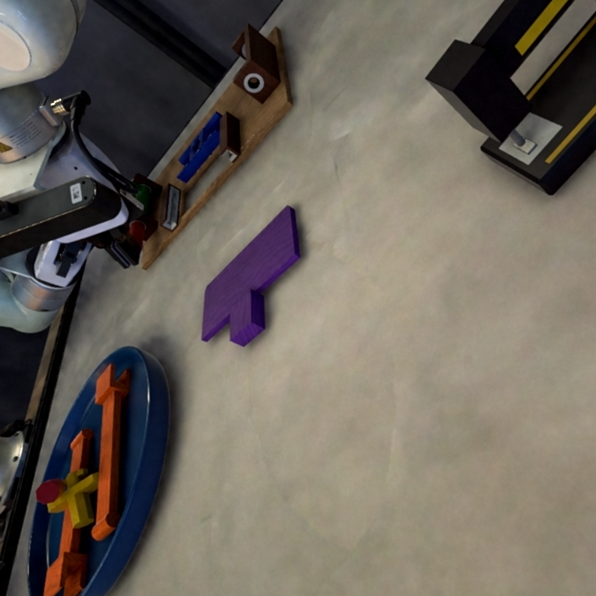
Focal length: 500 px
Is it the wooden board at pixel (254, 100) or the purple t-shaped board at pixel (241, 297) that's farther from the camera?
It's the wooden board.
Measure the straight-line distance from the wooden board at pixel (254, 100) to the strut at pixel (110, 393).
Estimated: 36 centimeters.
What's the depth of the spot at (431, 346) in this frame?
26 centimeters.
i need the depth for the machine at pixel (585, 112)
About 23 centimeters from the camera.
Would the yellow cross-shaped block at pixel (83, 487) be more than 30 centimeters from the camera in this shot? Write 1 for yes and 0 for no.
1
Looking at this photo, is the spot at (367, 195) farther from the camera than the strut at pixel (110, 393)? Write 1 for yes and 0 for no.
0
